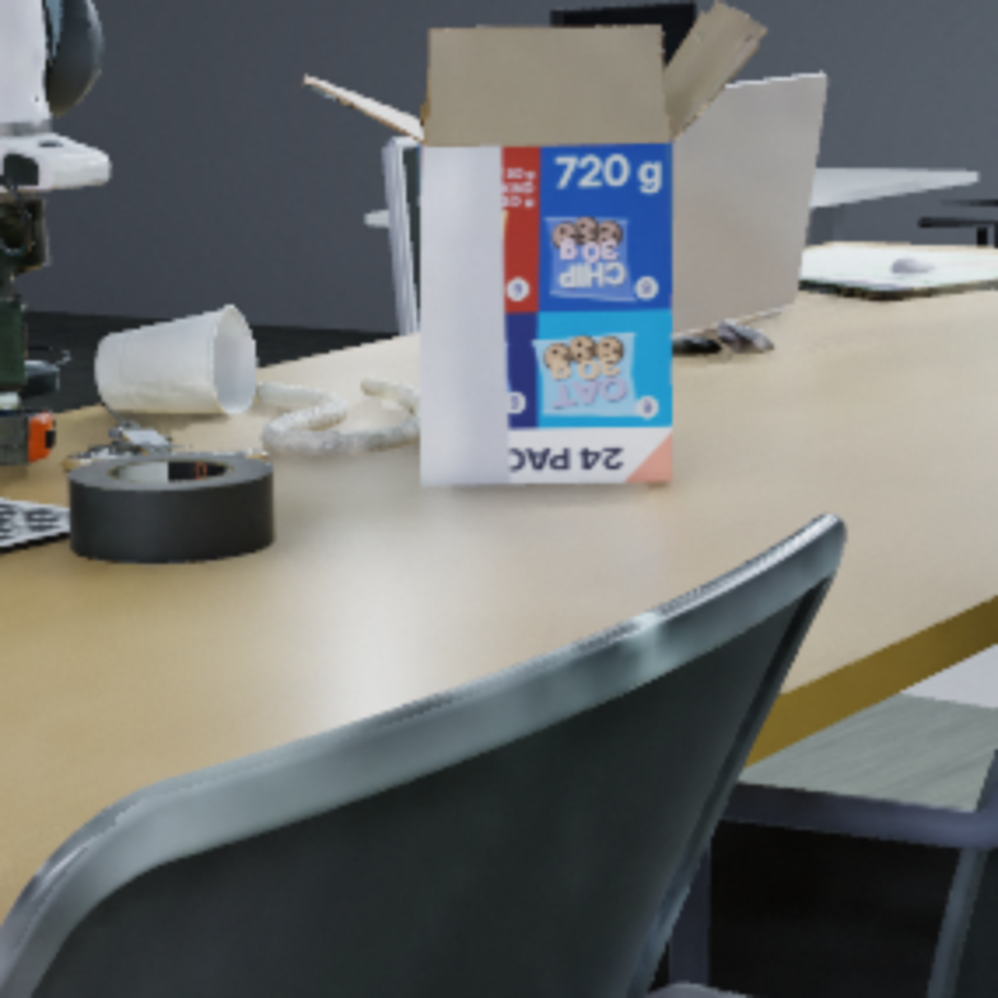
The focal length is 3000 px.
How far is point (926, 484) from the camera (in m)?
1.941
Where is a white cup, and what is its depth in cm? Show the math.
Position in the image: (218, 348)
Endpoints: (94, 360), (254, 360)
Span in pixels = 254 − 94 = 160 px
True span ≈ 13.0 cm
Distance = focal length × true span ÷ span in pixels = 3000 × 13.0 ÷ 160 = 243.8 cm
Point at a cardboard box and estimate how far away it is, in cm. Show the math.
Position in the image: (562, 372)
Endpoints: (533, 28), (577, 482)
Span in pixels = √((577 − 533)² + (482 − 28)²) = 456 px
True span ≈ 29.9 cm
Distance = focal length × true span ÷ span in pixels = 3000 × 29.9 ÷ 456 = 196.7 cm
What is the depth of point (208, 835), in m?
0.799
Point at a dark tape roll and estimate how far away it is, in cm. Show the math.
Position in the image: (218, 513)
Endpoints: (70, 507), (273, 507)
Span in pixels = 273 − 70 = 203 px
True span ≈ 12.2 cm
Distance = focal length × true span ÷ span in pixels = 3000 × 12.2 ÷ 203 = 180.3 cm
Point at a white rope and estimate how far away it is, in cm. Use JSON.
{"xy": [309, 428], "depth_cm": 224.0}
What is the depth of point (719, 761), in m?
1.156
